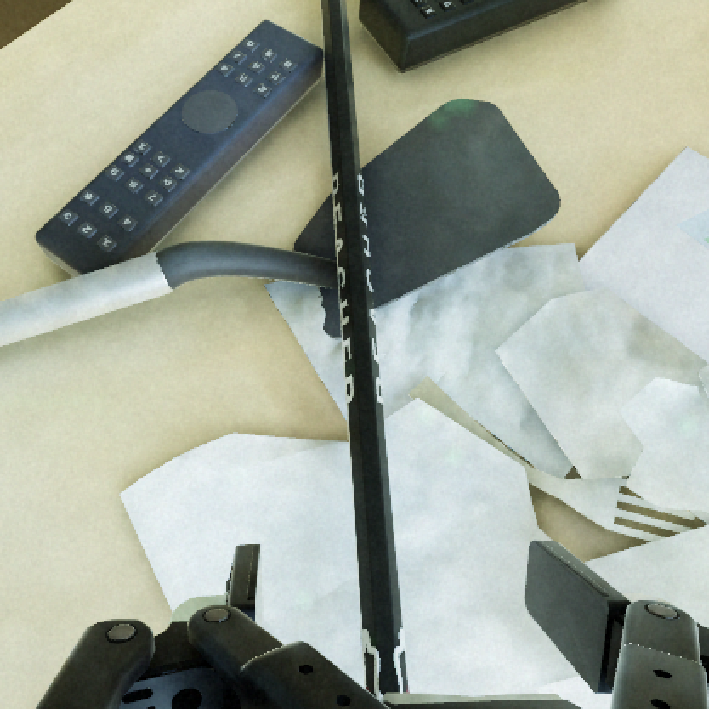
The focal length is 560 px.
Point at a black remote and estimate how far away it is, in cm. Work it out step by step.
Location: (116, 233)
Endpoints: (154, 121), (215, 186)
Span in pixels = sqrt((215 - 154)^2 + (186 - 121)^2) = 89 px
Real span: about 4.7 cm
Depth = focal length * real span / span in pixels = 560 * 4.7 / 89 = 29.6 cm
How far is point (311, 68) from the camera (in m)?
0.32
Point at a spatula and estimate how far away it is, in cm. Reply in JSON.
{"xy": [451, 165], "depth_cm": 27.9}
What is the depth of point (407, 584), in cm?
24.3
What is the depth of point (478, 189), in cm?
27.0
